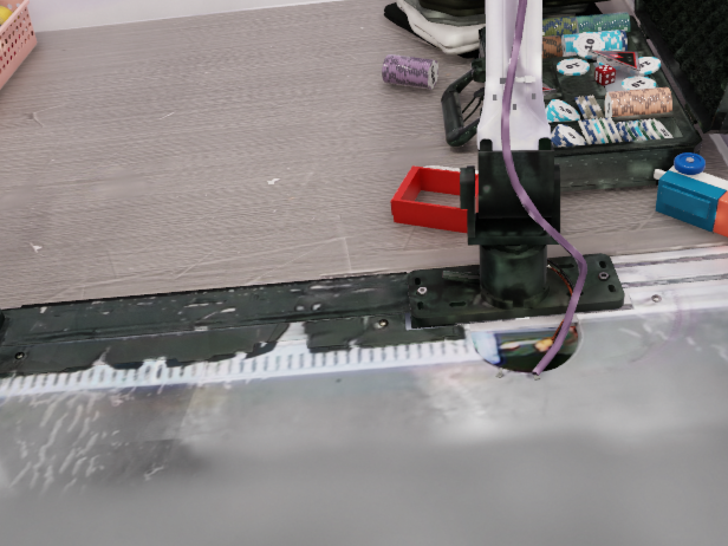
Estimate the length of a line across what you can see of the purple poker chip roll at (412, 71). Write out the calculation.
Real size ≈ 7.7 cm
Opposite edges: (381, 67), (438, 75)
Apparent size = √((438 - 381)² + (75 - 67)²) = 58 px
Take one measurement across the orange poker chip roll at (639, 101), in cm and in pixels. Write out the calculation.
Real size ≈ 7.3 cm
Opposite edges: (605, 104), (672, 99)
Apparent size = √((672 - 605)² + (104 - 99)²) = 67 px
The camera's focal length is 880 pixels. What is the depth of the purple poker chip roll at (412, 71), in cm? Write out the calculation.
Distance from the camera = focal length × real size / apparent size = 880 × 7.7 / 58 = 116.8 cm
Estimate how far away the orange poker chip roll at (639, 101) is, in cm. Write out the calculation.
Distance from the camera = focal length × real size / apparent size = 880 × 7.3 / 67 = 95.9 cm
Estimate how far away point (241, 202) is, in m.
1.03
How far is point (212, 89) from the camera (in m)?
1.26
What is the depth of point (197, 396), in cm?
78.9
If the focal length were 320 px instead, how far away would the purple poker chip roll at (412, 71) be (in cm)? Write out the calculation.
Distance from the camera = focal length × real size / apparent size = 320 × 7.7 / 58 = 42.5 cm
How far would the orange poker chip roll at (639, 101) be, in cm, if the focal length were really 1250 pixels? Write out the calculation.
Distance from the camera = focal length × real size / apparent size = 1250 × 7.3 / 67 = 136.2 cm
